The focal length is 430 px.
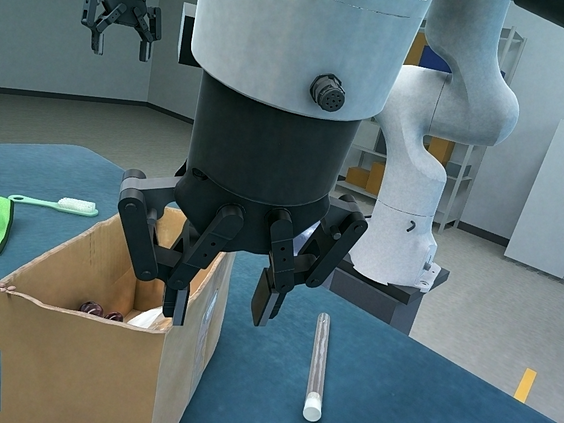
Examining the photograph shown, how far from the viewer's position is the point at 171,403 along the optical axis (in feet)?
1.215

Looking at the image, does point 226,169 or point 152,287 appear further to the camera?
point 152,287

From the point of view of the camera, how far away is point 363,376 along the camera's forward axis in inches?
21.85

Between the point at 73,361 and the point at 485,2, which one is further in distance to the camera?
the point at 485,2

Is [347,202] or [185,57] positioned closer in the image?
[185,57]

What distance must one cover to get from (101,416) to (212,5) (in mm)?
316

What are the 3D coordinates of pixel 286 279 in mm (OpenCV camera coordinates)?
(3, 42, 262)

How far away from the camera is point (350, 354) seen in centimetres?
59.4

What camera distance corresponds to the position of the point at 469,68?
65.5 centimetres

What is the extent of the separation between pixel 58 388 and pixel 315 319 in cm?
39.7

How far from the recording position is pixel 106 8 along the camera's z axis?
77.7cm

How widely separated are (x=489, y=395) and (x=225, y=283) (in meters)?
0.388

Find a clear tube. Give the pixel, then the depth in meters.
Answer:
[320, 336], 0.584 meters

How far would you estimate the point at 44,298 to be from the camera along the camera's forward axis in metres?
0.372

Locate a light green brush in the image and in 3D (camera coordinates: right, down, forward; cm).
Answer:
[72, 205], at (-40.2, -1.2, 82.1)

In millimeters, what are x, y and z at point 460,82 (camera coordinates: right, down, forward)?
(279, -202, 671)

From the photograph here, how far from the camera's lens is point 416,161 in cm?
74.8

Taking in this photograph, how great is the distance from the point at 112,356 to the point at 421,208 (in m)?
0.600

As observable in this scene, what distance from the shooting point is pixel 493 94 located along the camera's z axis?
26.70 inches
